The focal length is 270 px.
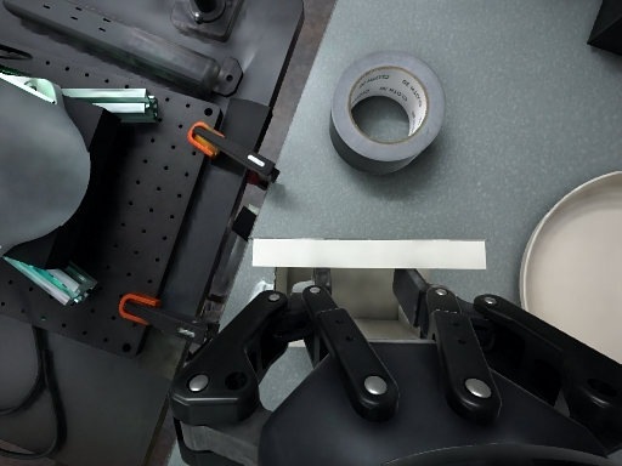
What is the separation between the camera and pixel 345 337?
8.7cm

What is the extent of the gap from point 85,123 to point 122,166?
0.175 feet

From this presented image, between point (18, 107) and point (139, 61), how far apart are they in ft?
0.439

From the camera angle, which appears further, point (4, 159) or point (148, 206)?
point (148, 206)

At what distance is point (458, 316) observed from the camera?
99mm

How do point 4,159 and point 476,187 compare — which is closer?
point 4,159

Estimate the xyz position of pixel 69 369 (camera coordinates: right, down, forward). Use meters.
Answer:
(-0.278, 0.157, 0.316)

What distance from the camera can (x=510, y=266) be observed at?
1.036 feet

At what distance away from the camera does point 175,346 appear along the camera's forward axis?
31.3 cm

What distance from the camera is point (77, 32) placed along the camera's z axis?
1.036 ft

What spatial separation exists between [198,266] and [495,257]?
34.3cm

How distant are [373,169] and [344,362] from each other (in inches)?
10.29

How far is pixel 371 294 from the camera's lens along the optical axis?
0.318m

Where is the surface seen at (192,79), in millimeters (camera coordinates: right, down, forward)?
(-133, -172, 308)

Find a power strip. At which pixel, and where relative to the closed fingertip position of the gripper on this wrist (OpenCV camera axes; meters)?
(198, 73), offset (-0.157, -0.204, 0.137)

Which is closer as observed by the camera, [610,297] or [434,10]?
[610,297]

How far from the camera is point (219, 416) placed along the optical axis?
0.072 metres

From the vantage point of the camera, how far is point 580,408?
0.075 metres
